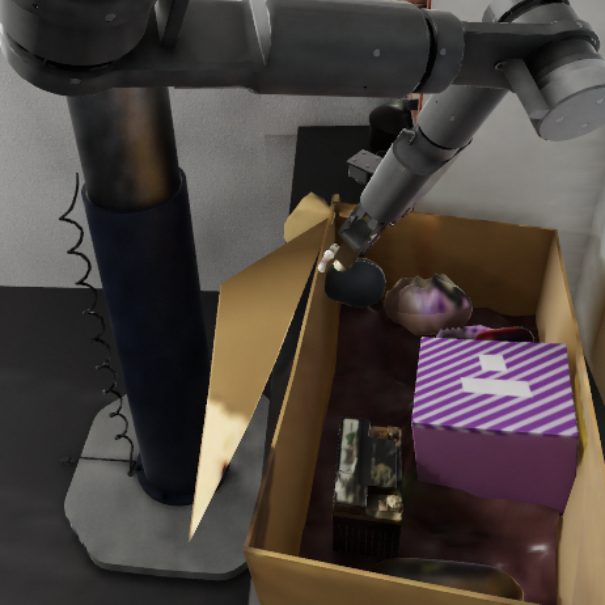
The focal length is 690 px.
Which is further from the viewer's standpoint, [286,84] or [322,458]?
[322,458]

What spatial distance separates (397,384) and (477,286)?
214 mm

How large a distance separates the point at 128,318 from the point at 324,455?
478 mm

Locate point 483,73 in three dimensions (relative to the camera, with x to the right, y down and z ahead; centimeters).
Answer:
(12.0, -15.4, 46.4)

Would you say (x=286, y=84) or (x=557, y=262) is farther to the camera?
(x=557, y=262)

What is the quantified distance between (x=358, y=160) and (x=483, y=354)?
1.002 feet

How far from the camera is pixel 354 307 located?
3.341ft

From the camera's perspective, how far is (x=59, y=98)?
172.6cm

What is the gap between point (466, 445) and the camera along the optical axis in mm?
795

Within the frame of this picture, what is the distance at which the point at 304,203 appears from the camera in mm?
1045

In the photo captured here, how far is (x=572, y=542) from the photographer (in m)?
0.777

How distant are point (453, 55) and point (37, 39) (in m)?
0.246

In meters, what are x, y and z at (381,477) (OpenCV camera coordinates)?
(0.080, 0.181, 0.787)

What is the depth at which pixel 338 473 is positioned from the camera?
790 millimetres

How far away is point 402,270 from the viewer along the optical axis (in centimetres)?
109.7

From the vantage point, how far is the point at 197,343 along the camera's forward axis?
1.322 meters

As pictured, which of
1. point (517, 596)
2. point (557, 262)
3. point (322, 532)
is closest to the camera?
point (517, 596)
